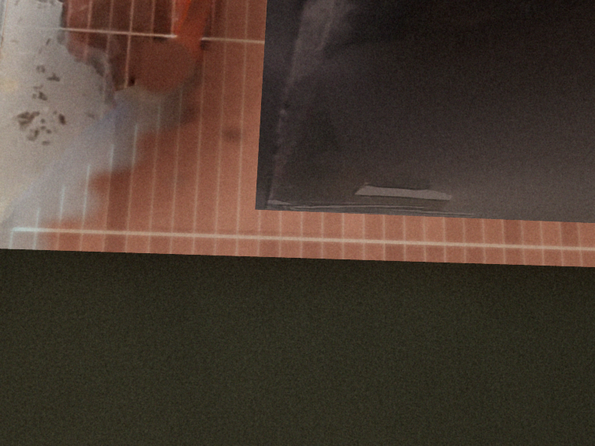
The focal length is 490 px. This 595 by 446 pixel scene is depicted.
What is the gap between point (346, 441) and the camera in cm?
87.2

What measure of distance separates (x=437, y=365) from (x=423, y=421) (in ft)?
0.342

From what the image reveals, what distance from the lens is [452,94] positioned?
0.316 m

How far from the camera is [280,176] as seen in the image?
1.698 ft

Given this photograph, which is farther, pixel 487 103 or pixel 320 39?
pixel 487 103

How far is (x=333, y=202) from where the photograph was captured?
2.075 feet

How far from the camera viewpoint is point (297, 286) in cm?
91.3

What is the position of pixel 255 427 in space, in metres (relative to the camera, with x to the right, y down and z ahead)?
(-0.075, 0.361, 0.861)

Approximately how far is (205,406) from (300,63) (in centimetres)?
73.1

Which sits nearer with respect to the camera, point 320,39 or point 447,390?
point 320,39

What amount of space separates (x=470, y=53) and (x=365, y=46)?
5.8 centimetres

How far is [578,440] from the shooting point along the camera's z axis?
0.912 metres

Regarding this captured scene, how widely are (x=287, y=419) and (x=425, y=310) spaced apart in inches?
12.77

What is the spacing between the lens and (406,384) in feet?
2.953

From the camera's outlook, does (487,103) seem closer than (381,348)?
Yes

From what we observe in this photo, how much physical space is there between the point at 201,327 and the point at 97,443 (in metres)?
0.256

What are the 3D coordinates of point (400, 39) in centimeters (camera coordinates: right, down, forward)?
(5.4, -9.5, 25.4)

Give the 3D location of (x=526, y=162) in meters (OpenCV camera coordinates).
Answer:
(0.212, -0.056, 0.451)

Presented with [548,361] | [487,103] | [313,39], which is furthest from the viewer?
[548,361]

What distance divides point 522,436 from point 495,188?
0.595 m

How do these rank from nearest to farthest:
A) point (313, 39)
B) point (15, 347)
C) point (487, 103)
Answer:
point (313, 39)
point (487, 103)
point (15, 347)

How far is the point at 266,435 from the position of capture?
33.89 inches

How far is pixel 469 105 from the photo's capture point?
332 millimetres
